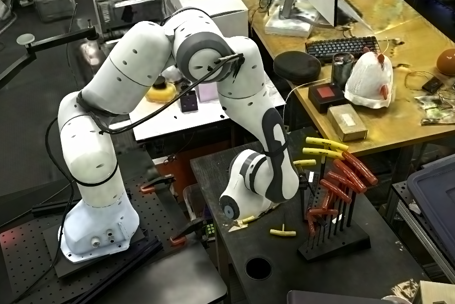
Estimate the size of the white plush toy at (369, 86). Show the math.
Real size ≈ 19.9 cm
Edges: (365, 106), (376, 52)
Apparent size = √((376 - 365)² + (106 - 52)²) = 55 px
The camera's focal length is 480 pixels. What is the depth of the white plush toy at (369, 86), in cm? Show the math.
Depth = focal length · real size / apparent size = 480 · 19.9 / 55 = 173.7 cm
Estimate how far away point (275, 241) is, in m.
1.488
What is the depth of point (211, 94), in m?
2.165
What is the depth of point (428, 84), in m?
1.900
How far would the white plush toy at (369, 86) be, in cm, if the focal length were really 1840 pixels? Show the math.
Depth = focal length · real size / apparent size = 1840 · 19.9 / 55 = 665.7 cm
